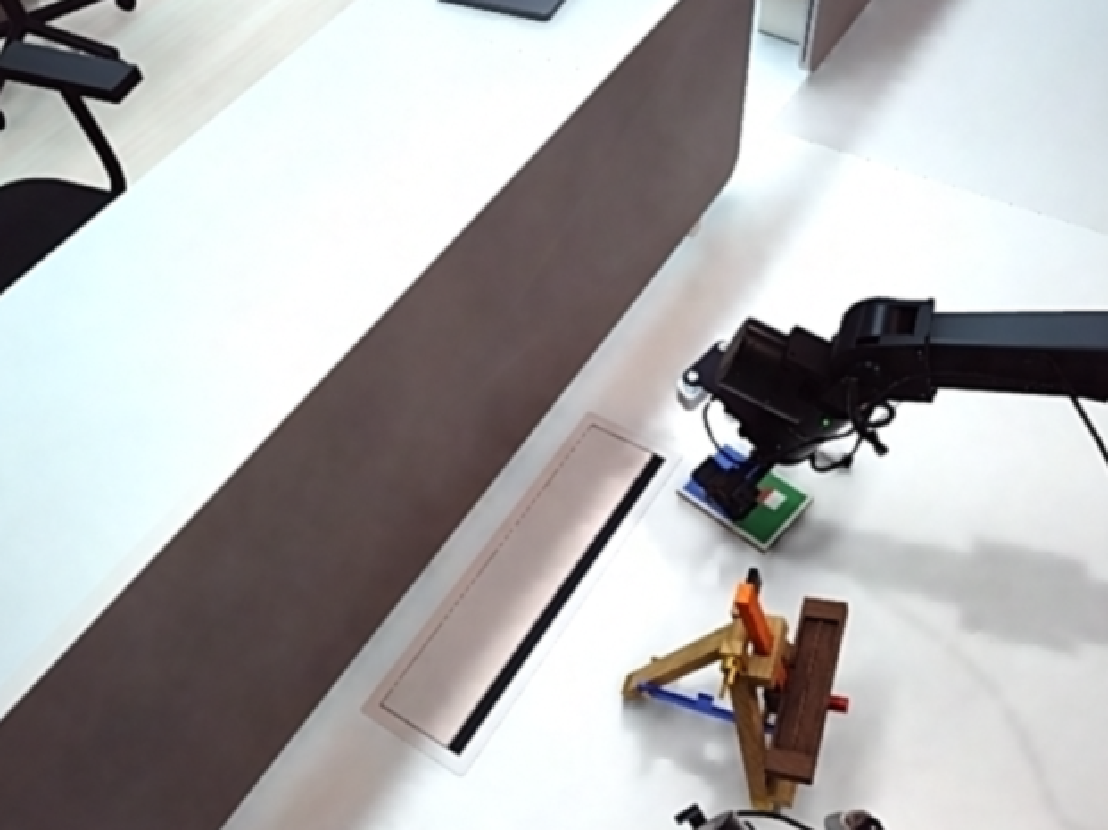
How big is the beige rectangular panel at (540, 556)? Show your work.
Physical span ≈ 36.6 cm
Opposite edges: (413, 726), (627, 441)
Span in the image = sqrt((627 - 413)^2 + (726 - 441)^2) = 356 px
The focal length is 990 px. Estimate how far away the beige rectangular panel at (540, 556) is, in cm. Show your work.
Distance = focal length * physical span / span in the image = 990 * 36.6 / 356 = 101.8 cm
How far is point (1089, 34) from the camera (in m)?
1.36
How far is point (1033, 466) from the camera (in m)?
0.99
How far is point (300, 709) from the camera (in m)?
0.87
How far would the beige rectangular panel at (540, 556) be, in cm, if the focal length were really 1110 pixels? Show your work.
Distance = focal length * physical span / span in the image = 1110 * 36.6 / 356 = 114.1 cm
